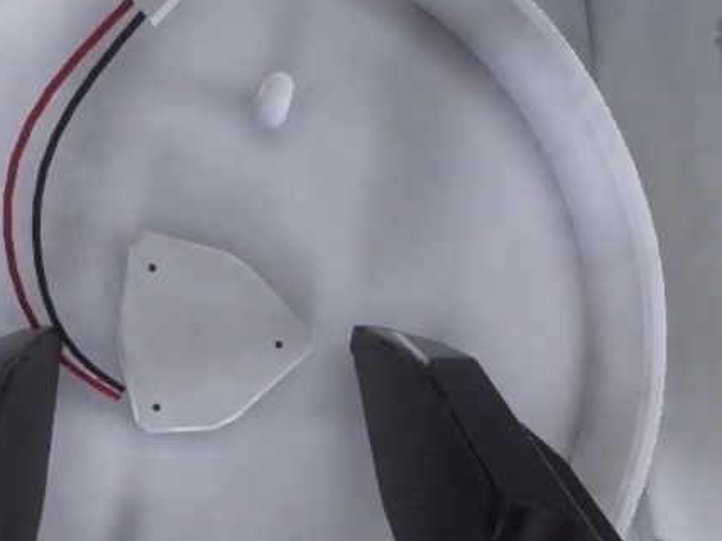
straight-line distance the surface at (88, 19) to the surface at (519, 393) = 11.1 cm
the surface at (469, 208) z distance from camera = 13.2 cm
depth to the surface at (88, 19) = 11.4 cm
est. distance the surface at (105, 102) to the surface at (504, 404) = 8.9 cm
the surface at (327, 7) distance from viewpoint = 12.8 cm
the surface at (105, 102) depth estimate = 11.3 cm
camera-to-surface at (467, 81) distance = 13.4 cm
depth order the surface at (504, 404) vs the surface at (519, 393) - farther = the surface at (519, 393)
